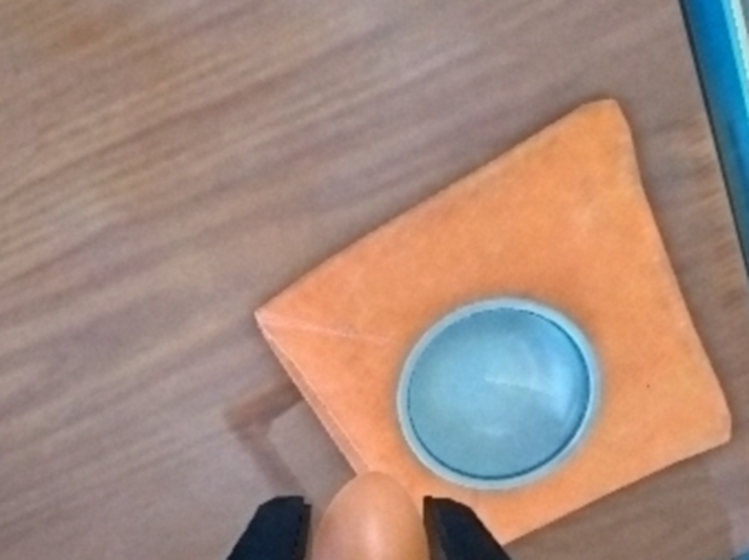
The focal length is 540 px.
Question: Quick one: gripper-relative move to the grey green bowl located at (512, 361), all three components? Answer in a sentence.
Answer: It's 5.9 cm to the right, 2.8 cm up and 6.8 cm forward.

